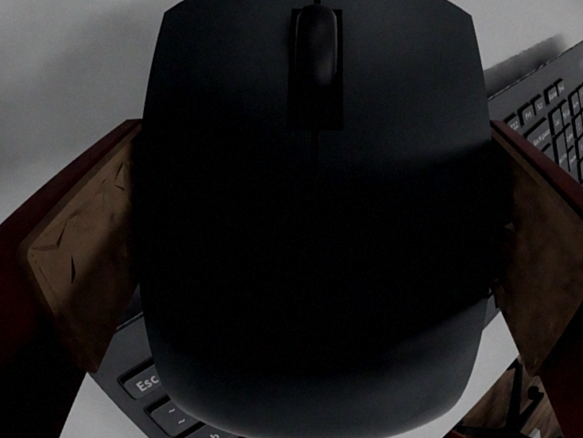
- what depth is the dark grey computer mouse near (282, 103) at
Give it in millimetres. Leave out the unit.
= 53
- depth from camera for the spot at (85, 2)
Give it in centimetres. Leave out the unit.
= 13.2
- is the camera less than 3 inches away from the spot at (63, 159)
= no
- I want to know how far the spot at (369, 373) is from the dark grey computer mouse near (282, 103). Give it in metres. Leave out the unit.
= 0.044
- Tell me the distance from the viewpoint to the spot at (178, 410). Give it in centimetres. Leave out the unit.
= 13.4
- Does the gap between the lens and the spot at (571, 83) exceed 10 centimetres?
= yes
